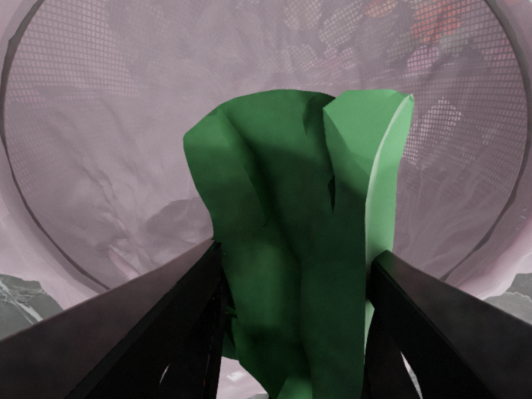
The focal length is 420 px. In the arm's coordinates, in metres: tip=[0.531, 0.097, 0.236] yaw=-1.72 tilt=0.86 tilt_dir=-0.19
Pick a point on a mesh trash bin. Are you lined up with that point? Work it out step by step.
Mesh trash bin: pixel (510, 37)
Spot straight below the gripper: (277, 325)
Gap right in the picture ~ 0.114 m
Gap up in the picture ~ 0.125 m
Picture right, in the arm's axes = (cos(yaw), sin(yaw)) = (cos(-1.72), sin(-1.72)) = (-0.149, -0.989)
Picture up, in the arm's axes = (-sin(yaw), cos(yaw)) = (0.989, -0.149)
Move = gap right * picture right + gap up * picture up = 0.114 * (-0.149, -0.989) + 0.125 * (0.989, -0.149) = (0.107, -0.131) m
New position = tip + move = (0.531, 0.097) + (0.107, -0.131) = (0.638, -0.034) m
Distance to move = sqrt(0.107**2 + (-0.131)**2) = 0.169 m
Lined up (within 0.02 m)? 0.169 >= 0.02, so no
